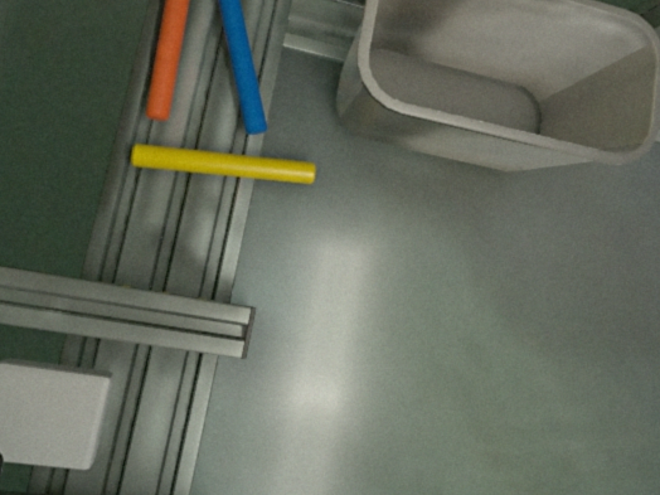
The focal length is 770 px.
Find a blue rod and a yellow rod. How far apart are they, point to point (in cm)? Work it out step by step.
Blue rod: pixel (236, 29), depth ≈ 48.5 cm
Yellow rod: pixel (290, 166), depth ≈ 48.2 cm
Difference in the image plane ≈ 9.4 cm
Depth difference = 48.5 - 48.2 = 0.3 cm
Total distance = √(difference in the image plane² + depth difference²) = √(9.4² + 0.3²) = 9.4 cm
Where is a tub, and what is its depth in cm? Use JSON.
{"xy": [585, 61], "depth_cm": 48.7}
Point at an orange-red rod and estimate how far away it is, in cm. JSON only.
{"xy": [174, 34], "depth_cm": 47.4}
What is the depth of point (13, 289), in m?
0.420
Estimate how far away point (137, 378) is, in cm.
46.5
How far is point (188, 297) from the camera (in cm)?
43.8
